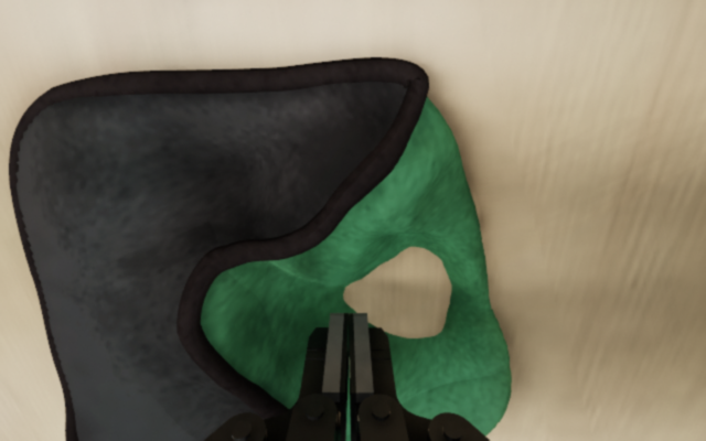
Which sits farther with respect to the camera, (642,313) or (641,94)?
(642,313)

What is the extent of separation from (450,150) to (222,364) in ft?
0.344

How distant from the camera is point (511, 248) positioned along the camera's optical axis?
0.524 feet

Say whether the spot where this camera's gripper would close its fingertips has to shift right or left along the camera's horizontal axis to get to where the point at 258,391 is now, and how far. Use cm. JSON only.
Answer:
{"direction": "left", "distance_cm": 3.3}

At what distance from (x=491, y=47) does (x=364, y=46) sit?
0.040m

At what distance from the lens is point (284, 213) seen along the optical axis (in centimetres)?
13.9

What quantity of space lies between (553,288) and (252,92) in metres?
0.140

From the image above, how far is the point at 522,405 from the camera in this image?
0.200 metres

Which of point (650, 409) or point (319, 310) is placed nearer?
point (319, 310)

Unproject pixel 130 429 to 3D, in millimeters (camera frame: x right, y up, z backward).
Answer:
(-82, -77, -149)

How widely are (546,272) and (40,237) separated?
0.192 metres

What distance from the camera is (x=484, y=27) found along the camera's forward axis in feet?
0.408

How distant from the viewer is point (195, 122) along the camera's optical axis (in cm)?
13.0

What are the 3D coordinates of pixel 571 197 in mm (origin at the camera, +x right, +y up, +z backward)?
(81, 8, -149)

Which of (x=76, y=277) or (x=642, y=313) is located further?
(x=642, y=313)

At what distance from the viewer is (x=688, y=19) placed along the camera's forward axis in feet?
0.398

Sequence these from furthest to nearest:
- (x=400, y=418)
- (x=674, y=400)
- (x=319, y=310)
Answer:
(x=674, y=400) > (x=319, y=310) > (x=400, y=418)

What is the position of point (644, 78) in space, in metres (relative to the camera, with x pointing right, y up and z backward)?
(0.094, 0.045, -0.129)

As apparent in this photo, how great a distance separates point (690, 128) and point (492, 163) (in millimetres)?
65

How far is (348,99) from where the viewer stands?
0.130 meters

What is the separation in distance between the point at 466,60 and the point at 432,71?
1.1cm

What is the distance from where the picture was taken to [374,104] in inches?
5.13

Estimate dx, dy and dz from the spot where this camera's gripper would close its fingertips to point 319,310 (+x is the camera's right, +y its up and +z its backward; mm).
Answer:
(-13, 7, -23)

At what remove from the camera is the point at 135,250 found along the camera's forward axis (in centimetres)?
13.7

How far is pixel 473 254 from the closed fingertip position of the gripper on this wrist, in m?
0.058

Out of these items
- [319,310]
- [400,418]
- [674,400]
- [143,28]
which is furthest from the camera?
[674,400]

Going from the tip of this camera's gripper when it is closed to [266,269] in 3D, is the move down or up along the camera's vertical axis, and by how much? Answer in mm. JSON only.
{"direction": "up", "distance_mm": 27}
